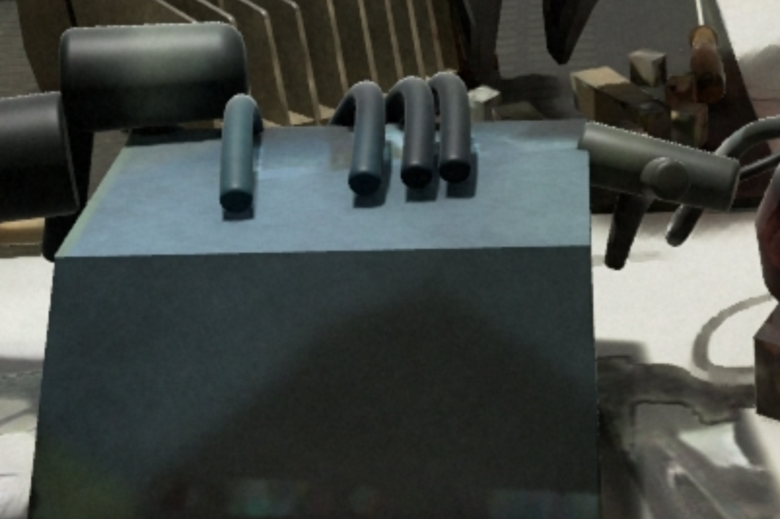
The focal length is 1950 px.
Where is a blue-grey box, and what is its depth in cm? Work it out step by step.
Location: (327, 321)
Edges: (48, 313), (592, 305)
Size in the image = sqrt((592 - 48)^2 + (313 - 305)^2) = 544 px
Physical size ≈ 14.5 cm
Depth = focal length * physical size / size in the image = 1950 * 14.5 / 544 = 52.0 cm
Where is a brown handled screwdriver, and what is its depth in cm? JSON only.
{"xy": [710, 41], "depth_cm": 90.0}
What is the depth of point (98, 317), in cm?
51.8
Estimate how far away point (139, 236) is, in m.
0.527
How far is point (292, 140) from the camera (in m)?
0.599
